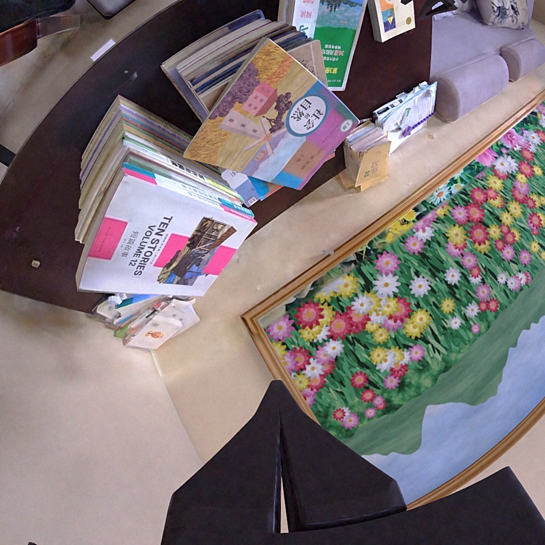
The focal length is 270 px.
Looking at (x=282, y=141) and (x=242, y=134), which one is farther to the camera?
(x=282, y=141)

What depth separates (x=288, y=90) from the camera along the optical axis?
0.304m

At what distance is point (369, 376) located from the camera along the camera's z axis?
748 millimetres

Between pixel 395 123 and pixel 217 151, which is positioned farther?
pixel 395 123

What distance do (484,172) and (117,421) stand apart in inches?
63.01

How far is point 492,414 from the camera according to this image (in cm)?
55.9

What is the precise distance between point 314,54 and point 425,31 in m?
0.696

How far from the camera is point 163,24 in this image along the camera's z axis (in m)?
0.309

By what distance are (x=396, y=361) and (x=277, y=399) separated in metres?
0.786

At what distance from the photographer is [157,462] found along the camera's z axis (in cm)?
67.1

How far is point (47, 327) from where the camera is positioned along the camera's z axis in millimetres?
628

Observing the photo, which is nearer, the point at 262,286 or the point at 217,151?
the point at 217,151

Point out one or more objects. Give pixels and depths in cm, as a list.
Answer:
- book (113, 162): 27.2 cm

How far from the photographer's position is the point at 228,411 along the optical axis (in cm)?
87.0

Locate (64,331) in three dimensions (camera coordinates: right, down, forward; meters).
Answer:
(-0.693, 0.198, 0.686)

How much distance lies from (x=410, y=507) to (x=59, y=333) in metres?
1.280

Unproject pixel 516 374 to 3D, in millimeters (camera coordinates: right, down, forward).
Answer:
(791, 332, 561)

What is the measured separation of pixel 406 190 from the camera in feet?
2.878
